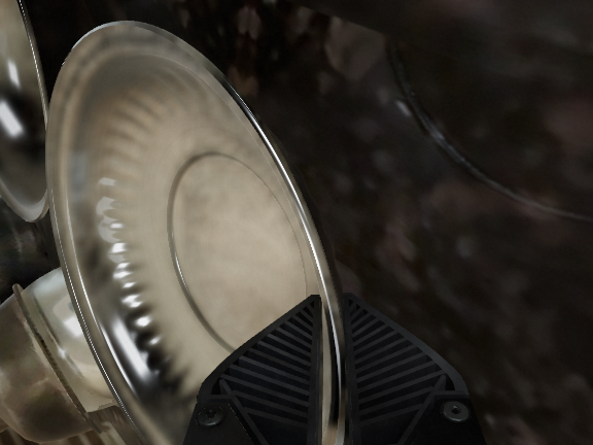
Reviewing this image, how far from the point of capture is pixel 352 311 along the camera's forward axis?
126 millimetres

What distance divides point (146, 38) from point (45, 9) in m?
0.144

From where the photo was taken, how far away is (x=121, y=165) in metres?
0.211

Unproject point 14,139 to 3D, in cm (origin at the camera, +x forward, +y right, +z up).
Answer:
(36.7, -21.1, 6.2)

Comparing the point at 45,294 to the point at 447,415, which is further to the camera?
the point at 45,294

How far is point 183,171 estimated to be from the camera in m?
0.197

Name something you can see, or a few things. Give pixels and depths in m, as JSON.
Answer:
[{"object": "dull brownish metal bowl", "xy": [12, 369], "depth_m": 0.385}]

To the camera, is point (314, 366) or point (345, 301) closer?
point (314, 366)

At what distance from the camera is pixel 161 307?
0.228 metres

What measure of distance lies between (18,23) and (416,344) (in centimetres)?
37.5

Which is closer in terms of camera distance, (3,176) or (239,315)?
(239,315)

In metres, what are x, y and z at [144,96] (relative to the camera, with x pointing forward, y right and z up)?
(0.180, -0.057, 0.047)

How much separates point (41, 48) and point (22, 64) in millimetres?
155

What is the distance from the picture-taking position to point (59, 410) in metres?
0.394

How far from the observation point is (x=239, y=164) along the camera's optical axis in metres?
0.171

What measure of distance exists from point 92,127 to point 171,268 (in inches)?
2.75

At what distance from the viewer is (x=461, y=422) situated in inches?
3.39

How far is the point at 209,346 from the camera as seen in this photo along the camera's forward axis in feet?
0.700
